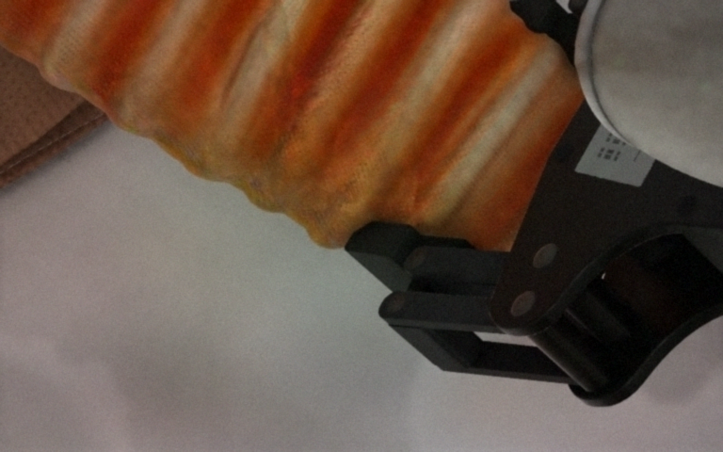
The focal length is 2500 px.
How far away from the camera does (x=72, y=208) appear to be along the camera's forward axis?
587mm

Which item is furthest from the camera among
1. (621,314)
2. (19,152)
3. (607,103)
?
(19,152)

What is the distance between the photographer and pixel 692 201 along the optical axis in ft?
1.358

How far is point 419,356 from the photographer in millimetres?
579

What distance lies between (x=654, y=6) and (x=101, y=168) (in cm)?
32.0

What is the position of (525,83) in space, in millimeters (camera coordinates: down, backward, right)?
(-28, -484, 32)

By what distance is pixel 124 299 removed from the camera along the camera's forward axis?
0.583 m

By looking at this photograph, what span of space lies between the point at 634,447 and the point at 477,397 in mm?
38

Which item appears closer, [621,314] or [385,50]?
[621,314]

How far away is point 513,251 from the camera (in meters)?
0.443

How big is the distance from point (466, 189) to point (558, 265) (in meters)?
0.054

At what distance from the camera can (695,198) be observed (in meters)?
0.414

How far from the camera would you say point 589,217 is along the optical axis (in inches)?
17.02

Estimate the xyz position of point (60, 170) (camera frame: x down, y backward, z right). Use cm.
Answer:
(-1.3, -58.8, -7.1)

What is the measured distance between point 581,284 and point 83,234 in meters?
0.191

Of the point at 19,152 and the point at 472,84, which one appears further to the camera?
the point at 19,152

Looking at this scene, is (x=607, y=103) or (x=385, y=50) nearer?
(x=607, y=103)

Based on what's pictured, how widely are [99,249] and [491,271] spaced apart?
16.0 centimetres

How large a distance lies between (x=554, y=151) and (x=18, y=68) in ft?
0.503

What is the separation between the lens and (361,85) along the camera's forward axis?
481mm

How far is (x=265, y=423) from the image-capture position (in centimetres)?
57.8

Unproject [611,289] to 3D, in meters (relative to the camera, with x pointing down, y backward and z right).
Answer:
(0.011, -0.442, 0.044)

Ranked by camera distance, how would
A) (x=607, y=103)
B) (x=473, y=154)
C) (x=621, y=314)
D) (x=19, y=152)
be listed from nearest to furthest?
1. (x=607, y=103)
2. (x=621, y=314)
3. (x=473, y=154)
4. (x=19, y=152)
